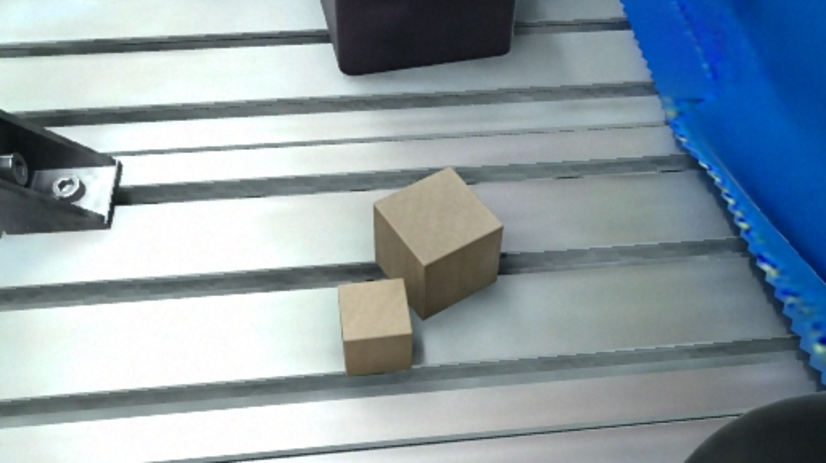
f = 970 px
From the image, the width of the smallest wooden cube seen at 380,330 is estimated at 2 cm.
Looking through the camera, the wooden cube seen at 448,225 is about 29 cm away.
